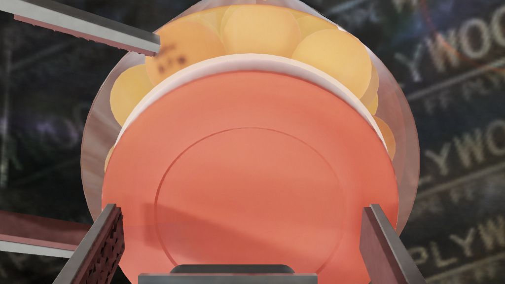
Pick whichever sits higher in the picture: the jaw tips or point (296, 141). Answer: Point (296, 141) is higher in the picture.
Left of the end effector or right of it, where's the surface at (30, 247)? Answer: Relative to the gripper, the surface at (30, 247) is on the left.
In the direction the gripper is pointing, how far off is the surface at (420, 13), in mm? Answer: To be level with the surface at (420, 13), the gripper must still advance 230 millimetres.
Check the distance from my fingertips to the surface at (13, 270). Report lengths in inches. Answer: The surface at (13, 270) lies roughly 14.4 inches from the fingertips.
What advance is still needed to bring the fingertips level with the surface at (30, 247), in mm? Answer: Along the gripper's pointing direction, the surface at (30, 247) lies ahead of the fingertips by 22 millimetres.
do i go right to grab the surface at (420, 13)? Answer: yep
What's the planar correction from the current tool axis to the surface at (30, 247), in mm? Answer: The in-plane displacement from the gripper axis to the surface at (30, 247) amounts to 97 millimetres left and 23 millimetres down.
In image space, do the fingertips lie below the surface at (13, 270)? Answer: Nope.
